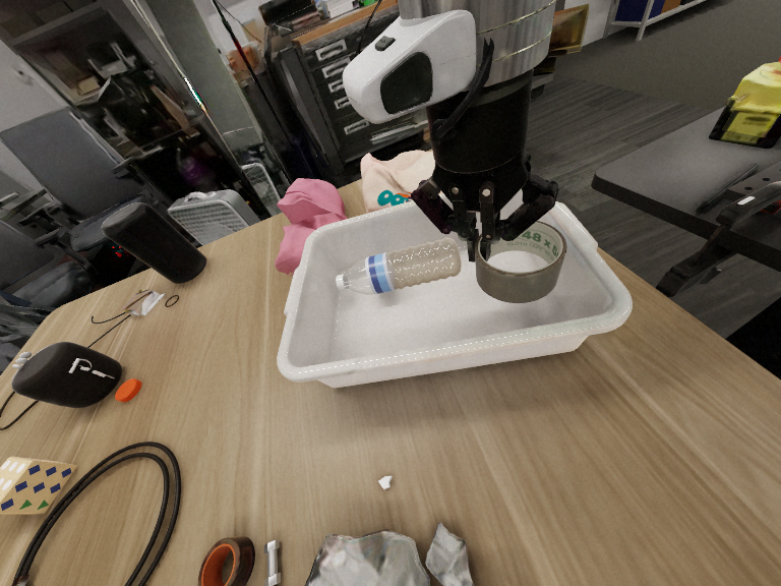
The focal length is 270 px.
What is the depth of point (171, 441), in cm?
38.6
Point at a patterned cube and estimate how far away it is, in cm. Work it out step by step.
Position in the image: (28, 476)
Edges: (38, 459), (38, 513)
Size in pixels = 513 - 459 = 54 px
Physical size ≈ 7.2 cm
Depth = focal length × physical size / size in pixels = 270 × 7.2 / 54 = 36.0 cm
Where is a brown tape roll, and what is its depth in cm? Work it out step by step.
Position in the image: (245, 567)
Edges: (203, 561), (253, 561)
Size in pixels = 253 - 203 = 50 px
Physical size ≈ 4.8 cm
Depth = focal length × physical size / size in pixels = 270 × 4.8 / 50 = 25.9 cm
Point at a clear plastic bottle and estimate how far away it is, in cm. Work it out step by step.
Position in the image: (418, 267)
Edges: (343, 283), (459, 254)
Size in pixels = √((459 - 343)² + (283 - 254)²) = 120 px
Physical size ≈ 18.3 cm
Depth = focal length × physical size / size in pixels = 270 × 18.3 / 120 = 41.2 cm
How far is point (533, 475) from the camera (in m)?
0.255
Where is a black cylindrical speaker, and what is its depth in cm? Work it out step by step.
Position in the image: (161, 237)
Edges: (142, 262), (169, 222)
Size in pixels = √((169 - 142)² + (262 - 222)²) = 48 px
Physical size ≈ 10.3 cm
Depth = focal length × physical size / size in pixels = 270 × 10.3 / 48 = 57.9 cm
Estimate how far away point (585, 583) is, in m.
0.207
